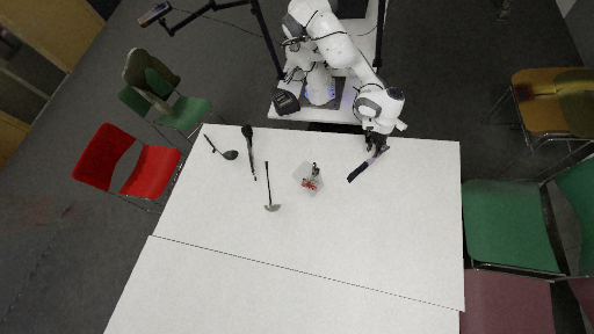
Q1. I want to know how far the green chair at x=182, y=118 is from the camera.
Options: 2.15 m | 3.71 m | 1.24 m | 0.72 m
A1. 2.15 m

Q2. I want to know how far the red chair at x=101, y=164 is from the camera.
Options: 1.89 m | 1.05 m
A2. 1.89 m

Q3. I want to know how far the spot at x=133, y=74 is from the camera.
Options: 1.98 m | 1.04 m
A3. 1.98 m

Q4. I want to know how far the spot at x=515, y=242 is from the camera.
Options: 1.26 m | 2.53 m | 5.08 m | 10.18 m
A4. 1.26 m

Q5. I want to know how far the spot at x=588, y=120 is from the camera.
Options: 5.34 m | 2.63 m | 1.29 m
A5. 1.29 m

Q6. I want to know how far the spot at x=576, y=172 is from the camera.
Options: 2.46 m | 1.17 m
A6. 1.17 m

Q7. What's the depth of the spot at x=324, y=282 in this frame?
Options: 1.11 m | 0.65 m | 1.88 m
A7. 1.11 m

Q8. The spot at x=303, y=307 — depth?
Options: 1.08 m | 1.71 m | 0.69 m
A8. 1.08 m

